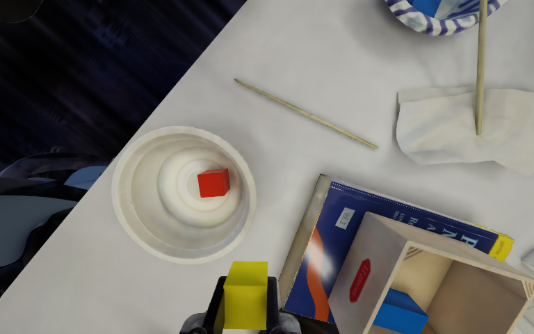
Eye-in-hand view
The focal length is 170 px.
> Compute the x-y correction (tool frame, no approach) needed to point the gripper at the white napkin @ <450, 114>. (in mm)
Right 251 millimeters, up 146 millimeters
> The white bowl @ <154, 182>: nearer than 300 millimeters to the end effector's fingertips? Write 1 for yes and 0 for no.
1
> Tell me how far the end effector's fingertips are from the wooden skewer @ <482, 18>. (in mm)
339 millimeters
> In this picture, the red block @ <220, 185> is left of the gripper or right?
Left
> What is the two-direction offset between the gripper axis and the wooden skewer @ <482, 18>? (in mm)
Right 233 millimeters, up 235 millimeters
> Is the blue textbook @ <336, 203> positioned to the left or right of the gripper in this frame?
Right
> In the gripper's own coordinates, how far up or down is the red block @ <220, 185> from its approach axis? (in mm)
Up 59 millimeters
